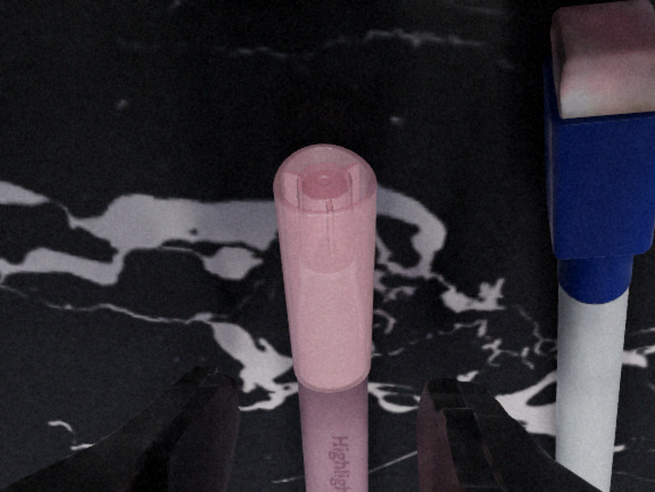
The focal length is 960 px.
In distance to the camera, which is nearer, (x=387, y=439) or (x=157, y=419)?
(x=157, y=419)

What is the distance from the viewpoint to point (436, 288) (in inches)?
5.60

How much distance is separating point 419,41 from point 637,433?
93 mm

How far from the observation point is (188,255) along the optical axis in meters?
0.140

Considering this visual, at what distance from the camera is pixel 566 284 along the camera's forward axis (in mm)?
126

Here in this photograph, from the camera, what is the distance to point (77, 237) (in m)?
0.139

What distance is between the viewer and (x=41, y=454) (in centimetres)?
18.6

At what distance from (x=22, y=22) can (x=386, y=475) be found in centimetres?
11.1

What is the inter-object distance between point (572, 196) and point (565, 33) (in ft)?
0.064

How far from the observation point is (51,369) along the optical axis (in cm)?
16.4

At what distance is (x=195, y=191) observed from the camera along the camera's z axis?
0.130 m

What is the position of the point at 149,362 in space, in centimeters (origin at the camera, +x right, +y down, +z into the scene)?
(-2.9, 1.9, 16.1)

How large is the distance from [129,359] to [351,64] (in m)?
0.072

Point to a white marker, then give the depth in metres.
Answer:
(579,335), 0.132 metres

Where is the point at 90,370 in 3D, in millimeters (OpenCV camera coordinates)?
(-40, 21, 163)

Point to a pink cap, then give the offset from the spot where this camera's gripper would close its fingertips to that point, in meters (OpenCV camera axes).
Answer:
[324, 317], offset (0.000, -0.007, -0.012)

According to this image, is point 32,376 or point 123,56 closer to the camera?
point 123,56

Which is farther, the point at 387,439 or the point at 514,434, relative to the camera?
the point at 387,439

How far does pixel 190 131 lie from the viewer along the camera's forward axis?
0.401ft
